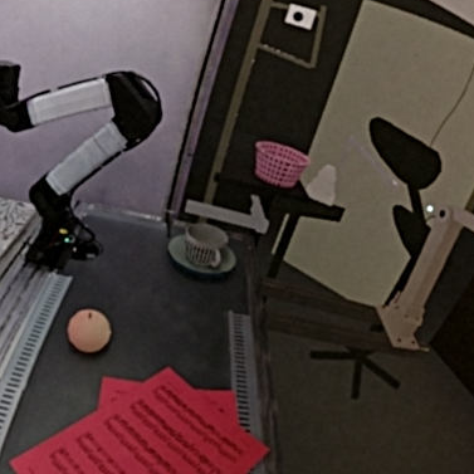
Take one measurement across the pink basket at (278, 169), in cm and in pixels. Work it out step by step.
True span ~ 15.0 cm
Edge pixels: (256, 157), (302, 173)
Span in pixels = sqrt((302 - 256)**2 + (173 - 157)**2) = 49 px
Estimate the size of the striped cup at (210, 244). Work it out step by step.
True span ~ 8.7 cm
Edge pixels: (185, 241), (224, 247)
Span in pixels = sqrt((224 - 185)**2 + (247 - 241)**2) = 39 px
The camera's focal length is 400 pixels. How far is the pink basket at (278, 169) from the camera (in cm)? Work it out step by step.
Distance = focal length * true span / span in pixels = 400 * 15.0 / 49 = 122.4 cm
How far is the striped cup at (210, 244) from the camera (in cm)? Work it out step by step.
Distance = focal length * true span / span in pixels = 400 * 8.7 / 39 = 89.2 cm
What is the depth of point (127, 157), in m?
0.956
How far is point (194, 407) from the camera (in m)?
0.587
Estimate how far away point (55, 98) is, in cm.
64.4
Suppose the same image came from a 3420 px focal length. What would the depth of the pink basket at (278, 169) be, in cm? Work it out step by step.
Distance = focal length * true span / span in pixels = 3420 * 15.0 / 49 = 1046.9 cm
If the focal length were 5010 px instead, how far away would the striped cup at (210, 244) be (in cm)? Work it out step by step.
Distance = focal length * true span / span in pixels = 5010 * 8.7 / 39 = 1117.6 cm
